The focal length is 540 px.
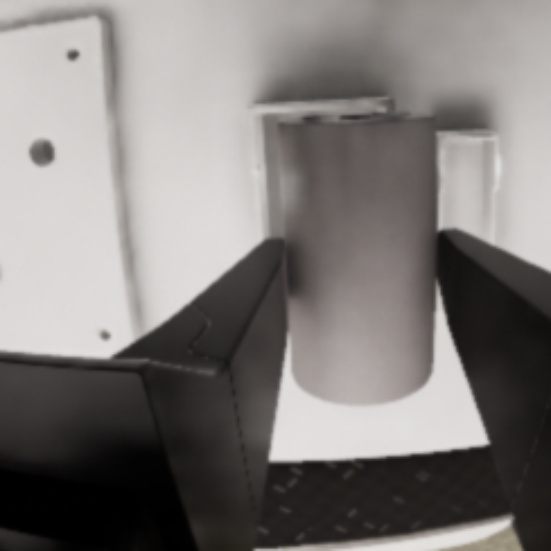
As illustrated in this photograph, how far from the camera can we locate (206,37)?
146mm

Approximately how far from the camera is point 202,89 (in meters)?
0.152

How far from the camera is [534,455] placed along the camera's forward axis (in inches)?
2.79

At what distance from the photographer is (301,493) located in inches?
8.20

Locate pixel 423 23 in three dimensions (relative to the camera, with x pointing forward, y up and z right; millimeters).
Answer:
(141, 73, 44)

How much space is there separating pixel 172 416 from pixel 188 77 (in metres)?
0.128

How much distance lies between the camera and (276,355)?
9.4cm

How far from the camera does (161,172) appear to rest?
0.161 meters

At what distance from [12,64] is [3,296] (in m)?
0.079

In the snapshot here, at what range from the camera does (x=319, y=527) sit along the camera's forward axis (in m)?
0.215

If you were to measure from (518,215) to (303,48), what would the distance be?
0.086 metres

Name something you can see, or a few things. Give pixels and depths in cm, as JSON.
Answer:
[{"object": "large grey cylinder", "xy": [378, 181], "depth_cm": 9.3}]

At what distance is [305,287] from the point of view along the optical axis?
0.106 metres

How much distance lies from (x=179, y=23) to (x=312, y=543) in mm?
211

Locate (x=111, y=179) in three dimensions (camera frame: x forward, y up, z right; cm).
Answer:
(15.5, 2.8, -4.9)
